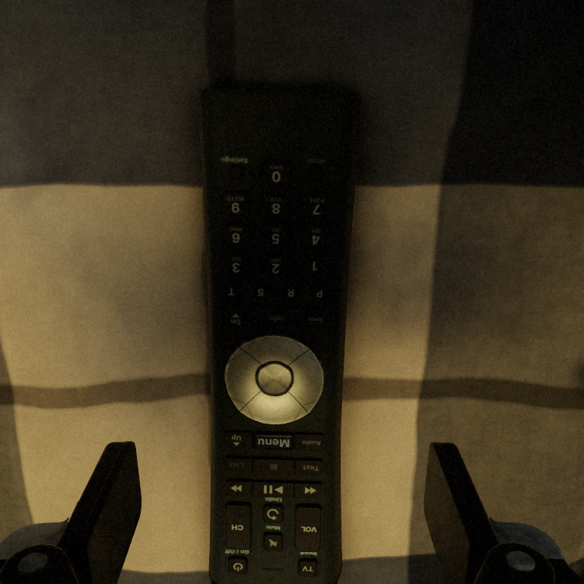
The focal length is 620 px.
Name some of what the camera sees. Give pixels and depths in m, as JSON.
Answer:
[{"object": "remote", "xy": [287, 419], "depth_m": 0.214}]

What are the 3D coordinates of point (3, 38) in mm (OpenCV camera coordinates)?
(-90, -79, 193)

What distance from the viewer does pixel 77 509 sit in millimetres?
126

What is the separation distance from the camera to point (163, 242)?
21.4 centimetres

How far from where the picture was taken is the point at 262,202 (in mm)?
191

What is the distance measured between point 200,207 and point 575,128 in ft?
0.41

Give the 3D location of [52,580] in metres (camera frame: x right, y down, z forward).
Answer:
(-0.041, 0.049, 0.105)

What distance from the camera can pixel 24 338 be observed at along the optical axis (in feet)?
0.71

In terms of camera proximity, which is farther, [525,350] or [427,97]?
[525,350]

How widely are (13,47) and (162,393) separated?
12.8 cm

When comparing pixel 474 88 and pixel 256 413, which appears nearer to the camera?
pixel 474 88

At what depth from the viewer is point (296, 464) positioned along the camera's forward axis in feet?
0.72

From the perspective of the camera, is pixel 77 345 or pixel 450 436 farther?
pixel 450 436

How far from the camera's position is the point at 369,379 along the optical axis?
0.769ft

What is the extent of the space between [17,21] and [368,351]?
15.9 centimetres

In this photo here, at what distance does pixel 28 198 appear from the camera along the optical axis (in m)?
0.20

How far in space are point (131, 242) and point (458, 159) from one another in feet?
0.38

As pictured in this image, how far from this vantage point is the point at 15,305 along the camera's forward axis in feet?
0.69
